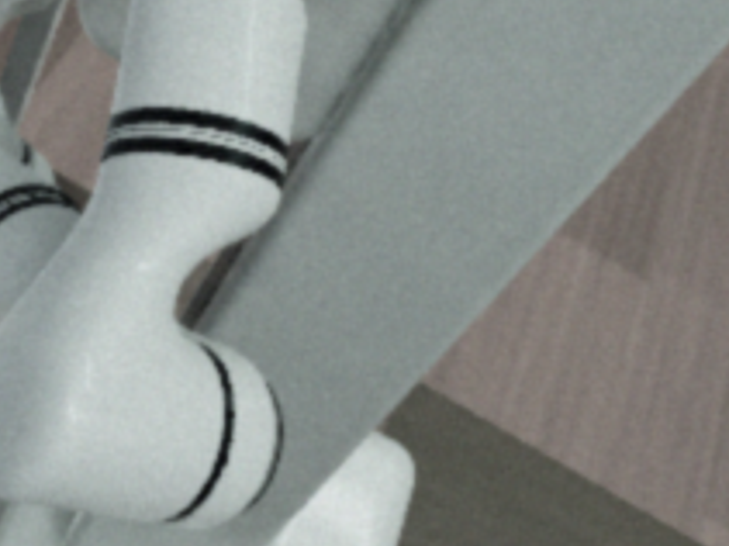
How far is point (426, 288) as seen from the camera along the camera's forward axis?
944 mm

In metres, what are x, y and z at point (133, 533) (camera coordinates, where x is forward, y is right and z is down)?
(1.291, -0.212, 0.238)

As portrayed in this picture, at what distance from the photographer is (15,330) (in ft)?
1.58

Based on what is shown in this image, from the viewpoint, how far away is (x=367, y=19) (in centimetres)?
80.1

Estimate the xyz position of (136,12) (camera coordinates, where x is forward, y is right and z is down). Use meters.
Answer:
(0.529, -0.087, -0.100)

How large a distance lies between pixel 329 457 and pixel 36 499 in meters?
0.66

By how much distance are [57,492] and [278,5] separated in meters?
0.20

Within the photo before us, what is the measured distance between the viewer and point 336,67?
83.3 cm

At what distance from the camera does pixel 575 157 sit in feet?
2.71

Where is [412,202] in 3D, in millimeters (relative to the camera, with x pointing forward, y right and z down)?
(888, 30, -45)

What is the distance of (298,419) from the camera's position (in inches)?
42.97

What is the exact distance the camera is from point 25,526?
1.37 meters

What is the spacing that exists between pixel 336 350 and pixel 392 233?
13.7cm

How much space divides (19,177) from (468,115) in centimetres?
31.1

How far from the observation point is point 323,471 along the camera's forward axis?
3.723 feet

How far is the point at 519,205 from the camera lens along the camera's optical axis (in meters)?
0.87
